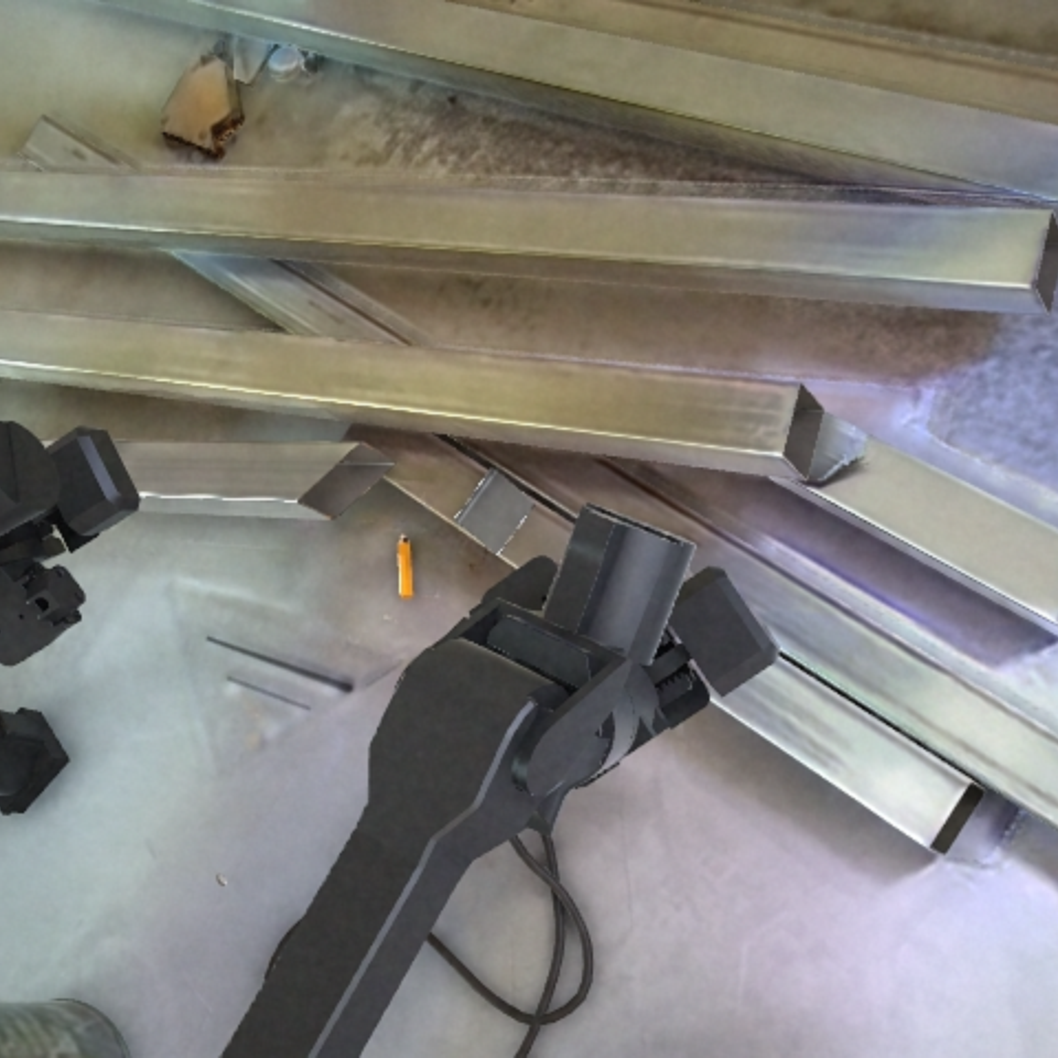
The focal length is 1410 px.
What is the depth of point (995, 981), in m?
0.81
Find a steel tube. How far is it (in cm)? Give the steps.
Pixel: (369, 223)
Opposite edges: (479, 272), (485, 187)
Span in the image = √((485 − 479)² + (272 − 187)²) = 85 px
True span ≈ 6.4 cm
Distance from the camera = focal length × true span ÷ span in the image = 1410 × 6.4 ÷ 85 = 106.2 cm
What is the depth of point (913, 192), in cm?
96.9
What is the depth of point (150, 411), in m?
1.23
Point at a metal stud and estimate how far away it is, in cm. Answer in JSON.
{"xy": [622, 419], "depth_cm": 90.6}
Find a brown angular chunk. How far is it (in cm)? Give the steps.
Pixel: (195, 98)
Opposite edges: (186, 143), (229, 68)
Span in the image = √((229 − 186)² + (143 − 68)²) = 86 px
True span ≈ 8.2 cm
Distance from the camera = focal length × true span ÷ span in the image = 1410 × 8.2 ÷ 86 = 134.4 cm
